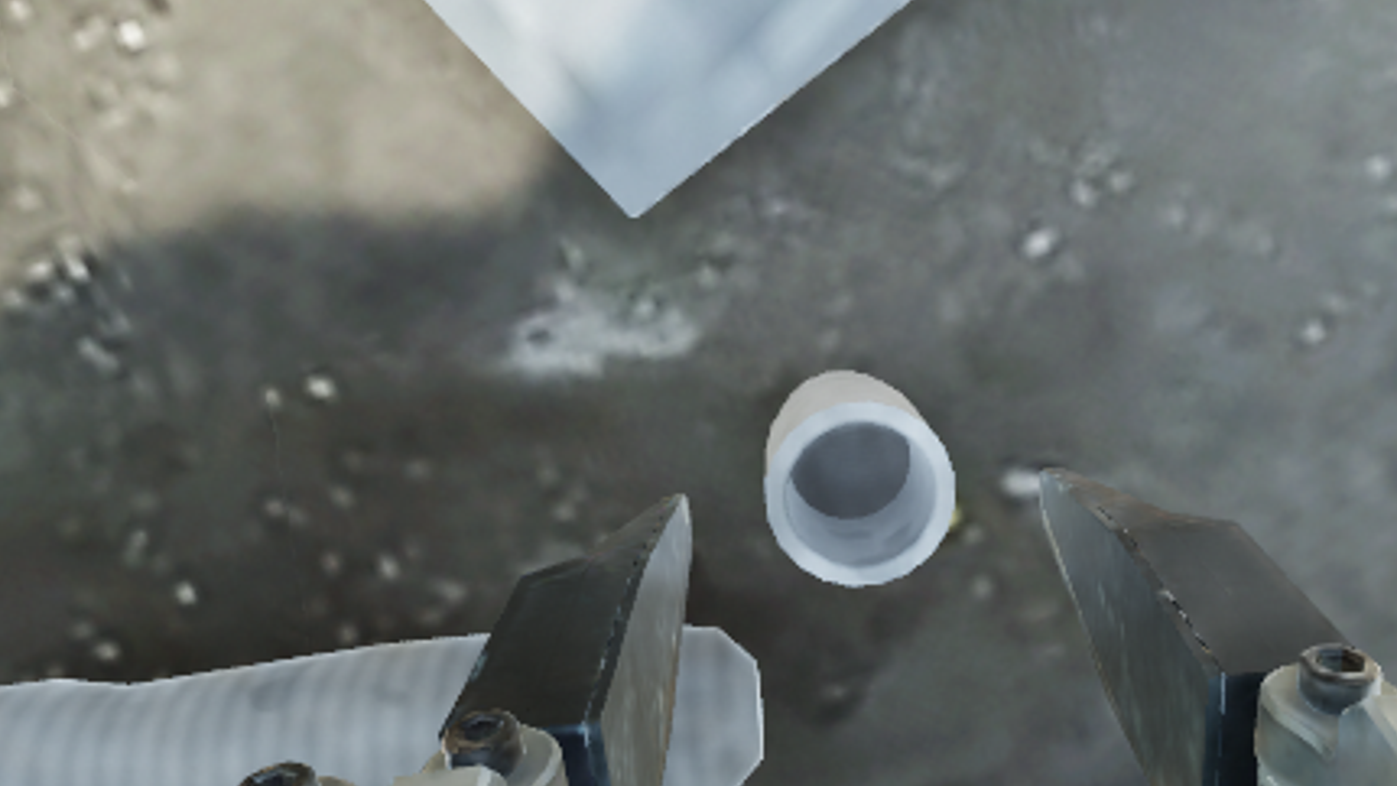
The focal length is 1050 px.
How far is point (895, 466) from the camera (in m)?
0.17
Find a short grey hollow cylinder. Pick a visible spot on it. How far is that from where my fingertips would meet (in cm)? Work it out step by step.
Where the fingertips would meet: at (864, 500), depth ≈ 14.0 cm
Short grey hollow cylinder: at (846, 446), depth ≈ 16.8 cm
Forward = object depth − fingertip depth = 16.8 − 14.0 = 2.8 cm
Right of the fingertips ≈ -0.2 cm
Down from the fingertips ≈ -0.7 cm
Distance = √(forward² + right² + down²) = √(2.8² + (-0.2)² + (-0.7)²) = 2.9 cm
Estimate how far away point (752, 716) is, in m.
0.17
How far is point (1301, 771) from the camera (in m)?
0.07
